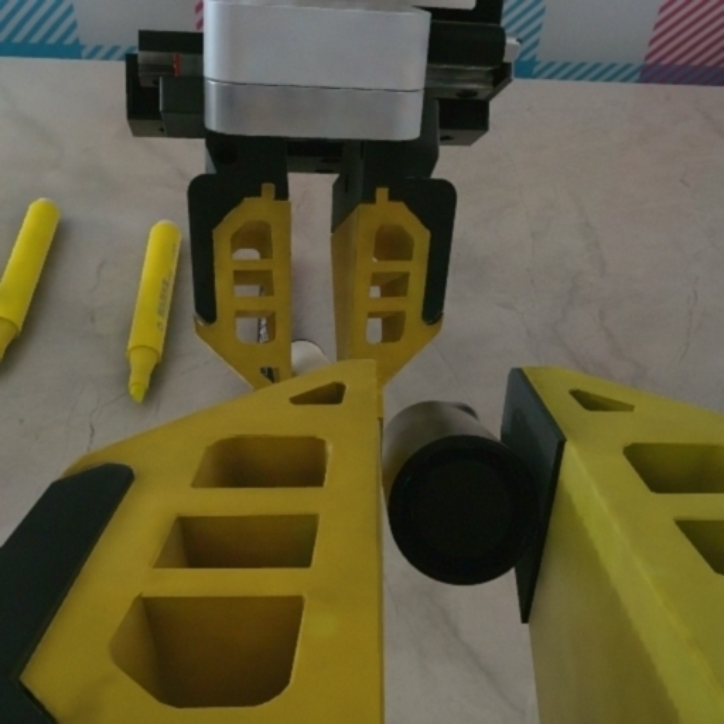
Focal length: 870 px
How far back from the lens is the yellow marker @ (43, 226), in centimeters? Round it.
about 44 cm
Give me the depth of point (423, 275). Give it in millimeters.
about 234 mm
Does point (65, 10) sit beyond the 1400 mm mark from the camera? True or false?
false
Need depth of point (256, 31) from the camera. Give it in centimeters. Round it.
about 15 cm
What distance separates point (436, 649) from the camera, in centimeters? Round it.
about 30 cm
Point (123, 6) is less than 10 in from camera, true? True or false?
false
